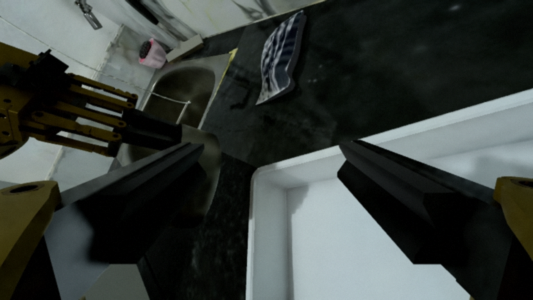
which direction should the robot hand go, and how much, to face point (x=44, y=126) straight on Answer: 20 cm left and 1 cm up
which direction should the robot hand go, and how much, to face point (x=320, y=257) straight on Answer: 6 cm right and 14 cm down
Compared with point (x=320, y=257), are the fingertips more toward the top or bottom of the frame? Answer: Top
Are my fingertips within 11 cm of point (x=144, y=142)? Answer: Nope
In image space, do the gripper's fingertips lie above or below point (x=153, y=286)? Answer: Above
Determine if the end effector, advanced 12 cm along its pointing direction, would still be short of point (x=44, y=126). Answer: Nope
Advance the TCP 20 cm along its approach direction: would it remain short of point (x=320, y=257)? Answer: Nope
